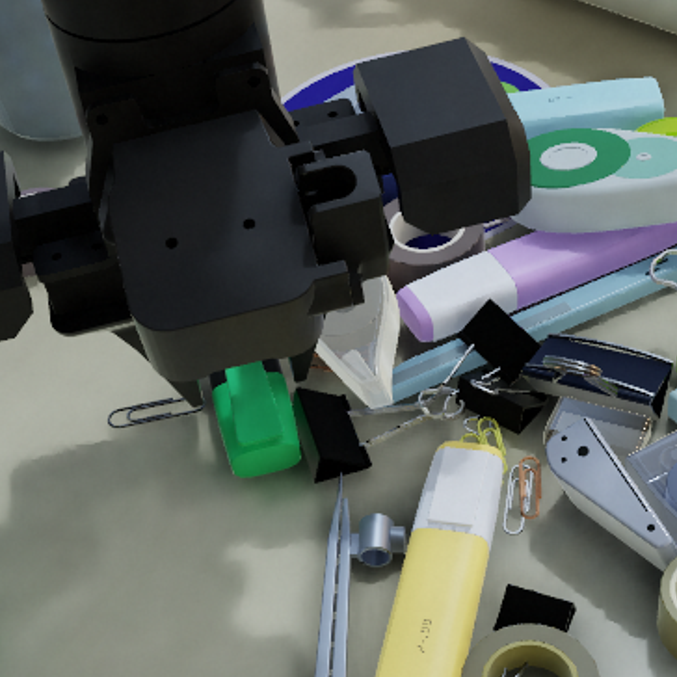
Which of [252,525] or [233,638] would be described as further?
[252,525]

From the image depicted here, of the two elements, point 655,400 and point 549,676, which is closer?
point 549,676

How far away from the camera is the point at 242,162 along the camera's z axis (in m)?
0.367

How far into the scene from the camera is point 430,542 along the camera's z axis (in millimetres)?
423

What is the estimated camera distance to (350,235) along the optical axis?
0.355 m

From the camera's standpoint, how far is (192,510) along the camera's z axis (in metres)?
0.463

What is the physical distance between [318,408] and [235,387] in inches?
1.14

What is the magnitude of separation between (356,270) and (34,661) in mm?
166

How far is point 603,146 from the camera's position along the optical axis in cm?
51.8

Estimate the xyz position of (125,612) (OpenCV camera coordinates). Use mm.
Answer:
(-66, 85, 437)

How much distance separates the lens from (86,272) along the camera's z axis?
0.407 meters

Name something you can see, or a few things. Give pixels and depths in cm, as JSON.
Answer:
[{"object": "yellow highlighter", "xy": [443, 603], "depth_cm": 40.8}, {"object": "correction tape", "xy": [607, 183], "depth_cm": 49.7}, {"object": "binder clip", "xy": [497, 339], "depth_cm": 48.3}]

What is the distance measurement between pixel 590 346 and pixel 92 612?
7.19 inches

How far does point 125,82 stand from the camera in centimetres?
36.4

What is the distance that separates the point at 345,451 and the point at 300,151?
0.423 feet

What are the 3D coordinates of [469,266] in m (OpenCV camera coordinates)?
(0.045, -0.025, 0.503)

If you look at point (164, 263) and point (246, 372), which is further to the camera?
point (246, 372)

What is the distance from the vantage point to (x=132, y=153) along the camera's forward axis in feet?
1.213
